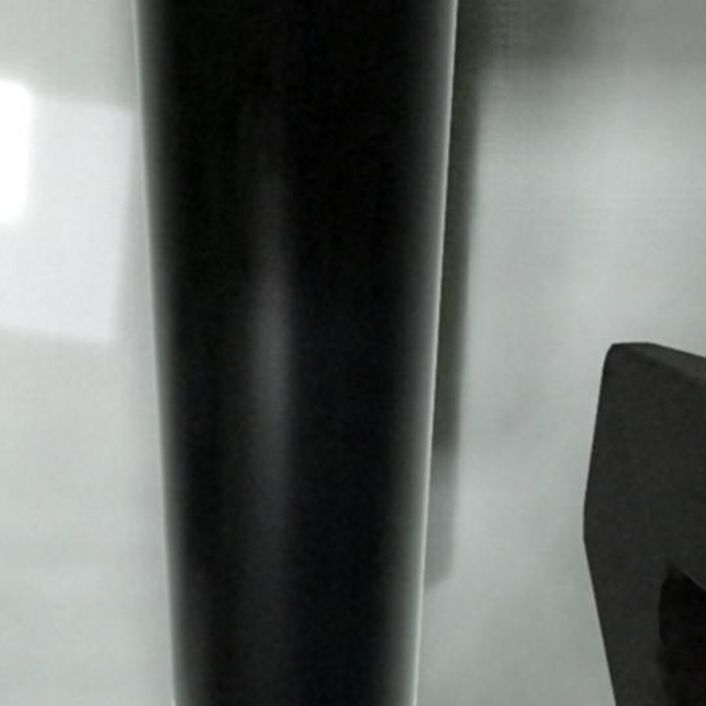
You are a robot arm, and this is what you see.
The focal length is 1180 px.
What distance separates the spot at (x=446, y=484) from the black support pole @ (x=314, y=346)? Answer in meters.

approximately 0.046 m

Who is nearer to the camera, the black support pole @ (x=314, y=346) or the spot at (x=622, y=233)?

the black support pole @ (x=314, y=346)

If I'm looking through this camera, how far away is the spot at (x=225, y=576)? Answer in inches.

approximately 4.5 in

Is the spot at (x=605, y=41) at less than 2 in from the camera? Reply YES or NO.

NO

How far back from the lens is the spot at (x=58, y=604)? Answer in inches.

approximately 5.8 in

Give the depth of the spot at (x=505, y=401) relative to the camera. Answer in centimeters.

approximately 13.8 cm

